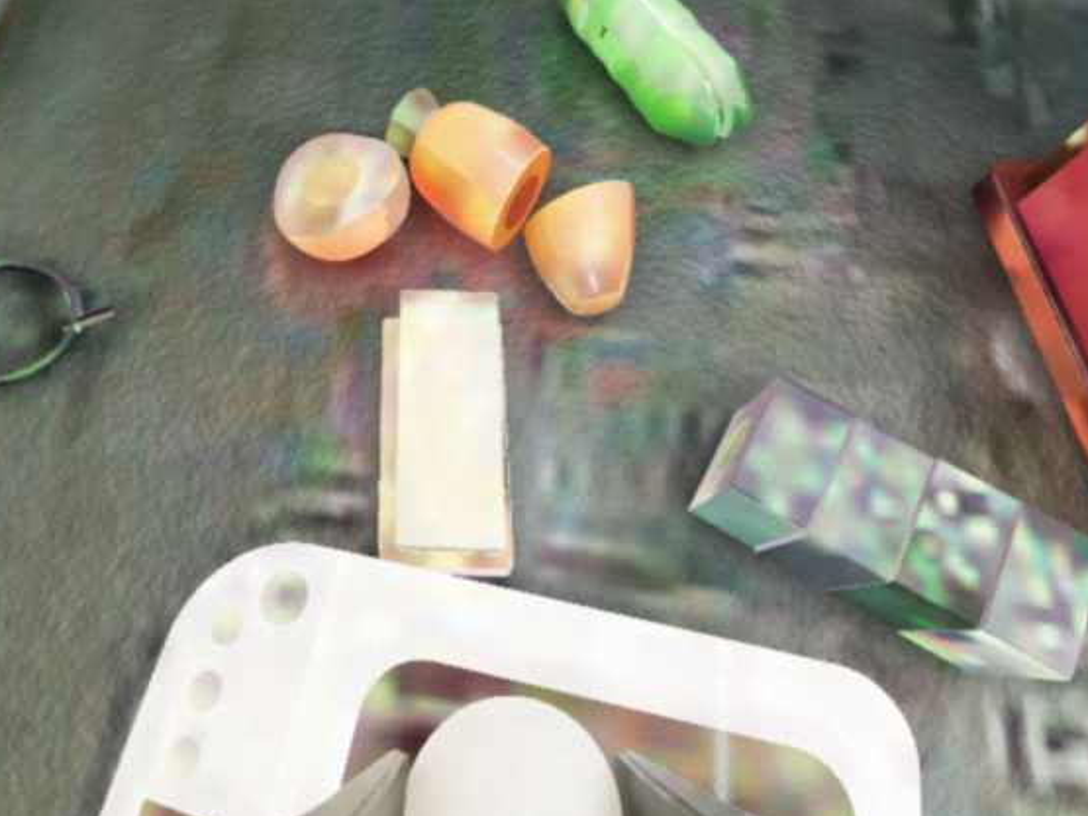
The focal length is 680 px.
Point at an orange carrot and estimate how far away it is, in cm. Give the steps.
Pixel: (489, 201)
Endpoints: (392, 112), (532, 206)
Apparent size = sqrt((532 - 392)^2 + (206 - 112)^2) = 169 px
Physical size ≈ 5.6 cm
Depth = focal length * physical size / apparent size = 680 * 5.6 / 169 = 22.5 cm
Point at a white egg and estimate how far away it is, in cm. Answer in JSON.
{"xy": [504, 815], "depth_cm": 9.2}
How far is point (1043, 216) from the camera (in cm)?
22.7
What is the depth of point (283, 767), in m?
0.154
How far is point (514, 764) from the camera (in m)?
0.097
